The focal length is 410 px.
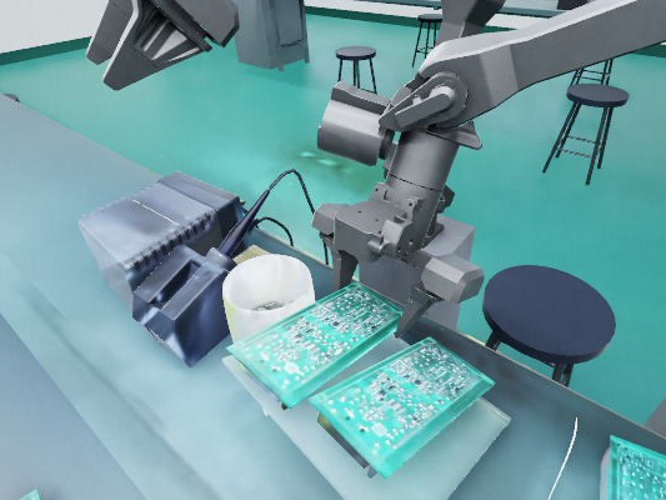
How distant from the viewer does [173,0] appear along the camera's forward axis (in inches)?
10.78

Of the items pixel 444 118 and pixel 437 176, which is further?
pixel 437 176

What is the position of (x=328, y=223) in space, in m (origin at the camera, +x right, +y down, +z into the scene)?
(-0.005, -0.029, 0.438)

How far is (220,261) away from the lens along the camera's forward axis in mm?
498

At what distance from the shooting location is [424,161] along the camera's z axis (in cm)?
36.8

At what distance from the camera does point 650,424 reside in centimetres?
60.8

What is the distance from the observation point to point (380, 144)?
0.378m

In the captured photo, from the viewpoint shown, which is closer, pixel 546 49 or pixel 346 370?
pixel 546 49

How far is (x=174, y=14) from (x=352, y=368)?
33.1cm

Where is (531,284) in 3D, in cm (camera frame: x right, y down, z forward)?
(49.7, 8.6, 99.7)

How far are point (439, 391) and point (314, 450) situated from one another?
0.414ft

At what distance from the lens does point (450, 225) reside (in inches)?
26.71

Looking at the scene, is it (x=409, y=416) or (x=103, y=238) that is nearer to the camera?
(x=409, y=416)

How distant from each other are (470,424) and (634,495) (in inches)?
5.39

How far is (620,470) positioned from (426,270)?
0.784 ft

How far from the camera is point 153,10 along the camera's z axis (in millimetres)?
283

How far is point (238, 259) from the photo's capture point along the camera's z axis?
23.26 inches
